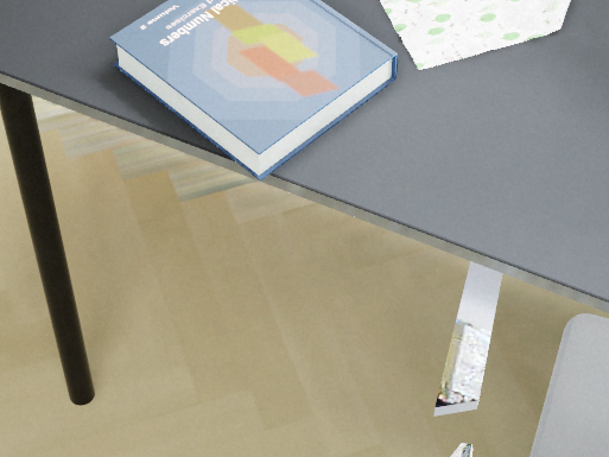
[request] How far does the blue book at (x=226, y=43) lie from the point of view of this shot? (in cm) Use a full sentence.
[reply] The distance from the camera to the blue book at (x=226, y=43) is 154 centimeters.
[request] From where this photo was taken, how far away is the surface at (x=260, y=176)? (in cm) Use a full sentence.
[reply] Along the camera's viewing axis, the surface at (x=260, y=176) is 148 centimeters out.
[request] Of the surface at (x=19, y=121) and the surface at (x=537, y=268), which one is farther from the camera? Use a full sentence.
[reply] Of the pair the surface at (x=537, y=268) and the surface at (x=19, y=121), the one farther out is the surface at (x=19, y=121).
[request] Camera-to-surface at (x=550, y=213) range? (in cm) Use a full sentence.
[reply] The camera is separated from the surface at (x=550, y=213) by 145 centimeters.
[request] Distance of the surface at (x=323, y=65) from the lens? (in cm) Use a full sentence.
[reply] Along the camera's viewing axis, the surface at (x=323, y=65) is 152 centimeters out.
